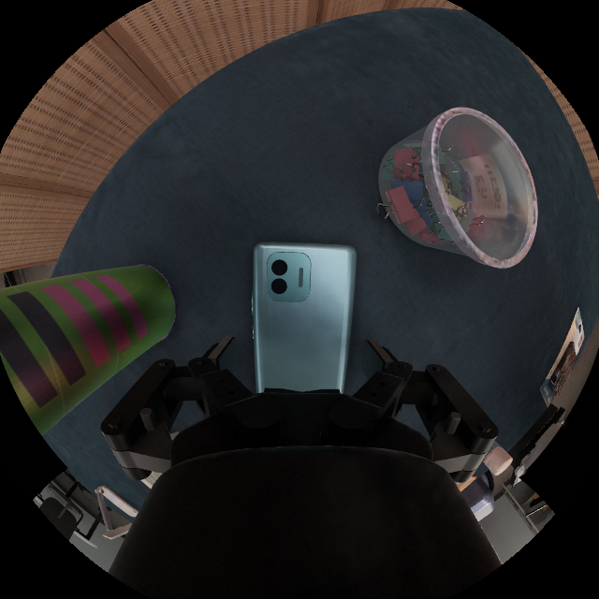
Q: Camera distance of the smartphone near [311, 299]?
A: 16.3 cm
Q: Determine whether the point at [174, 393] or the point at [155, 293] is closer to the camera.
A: the point at [174, 393]
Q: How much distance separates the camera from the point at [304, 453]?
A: 2.7 cm
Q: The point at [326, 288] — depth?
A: 16.2 cm
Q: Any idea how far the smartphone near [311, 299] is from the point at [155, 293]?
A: 11.3 cm
